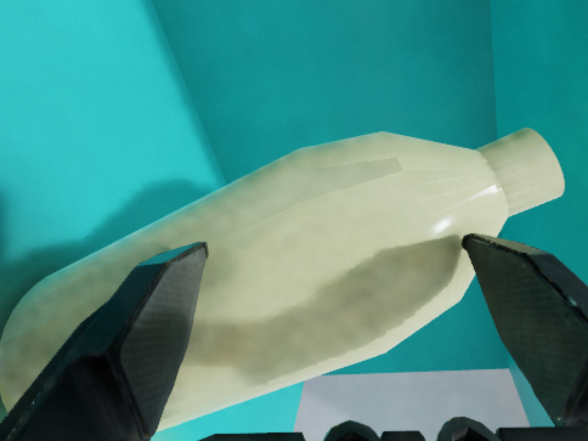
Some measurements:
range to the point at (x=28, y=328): 5.6 inches
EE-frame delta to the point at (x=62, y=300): 4.3 inches to the left, 1.5 inches down, 0.7 inches forward
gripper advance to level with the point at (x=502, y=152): 1.1 inches
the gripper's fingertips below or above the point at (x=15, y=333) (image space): above
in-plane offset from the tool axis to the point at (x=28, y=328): 4.9 inches to the left, 1.9 inches down
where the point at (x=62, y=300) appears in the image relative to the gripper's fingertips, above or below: below
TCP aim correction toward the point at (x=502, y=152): 2.5 inches to the right, 0.8 inches up
